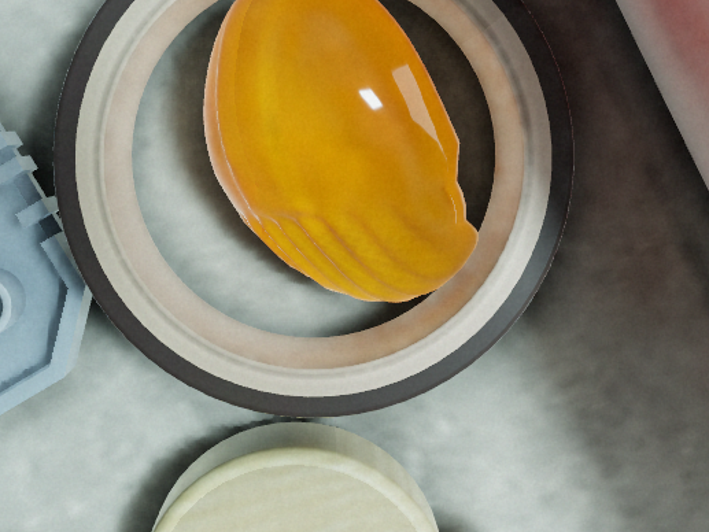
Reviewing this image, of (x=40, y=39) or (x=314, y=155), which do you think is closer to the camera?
(x=314, y=155)

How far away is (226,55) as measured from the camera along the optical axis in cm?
10.4

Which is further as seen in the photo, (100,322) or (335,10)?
(100,322)

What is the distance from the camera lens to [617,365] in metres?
0.128

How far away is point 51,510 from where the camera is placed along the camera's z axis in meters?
0.129

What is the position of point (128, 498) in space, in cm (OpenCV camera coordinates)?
(-2.5, 2.6, 12.9)

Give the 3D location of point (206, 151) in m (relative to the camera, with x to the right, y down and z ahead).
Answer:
(-0.016, -0.013, 0.125)

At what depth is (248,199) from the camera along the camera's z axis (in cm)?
10.8

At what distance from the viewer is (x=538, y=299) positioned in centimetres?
12.7

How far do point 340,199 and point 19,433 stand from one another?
0.050 meters

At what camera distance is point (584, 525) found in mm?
131

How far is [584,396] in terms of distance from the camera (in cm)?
12.9

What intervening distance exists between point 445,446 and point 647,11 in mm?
52

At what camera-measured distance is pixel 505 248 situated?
0.109m

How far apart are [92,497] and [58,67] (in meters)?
0.048

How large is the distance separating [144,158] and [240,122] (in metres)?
0.026
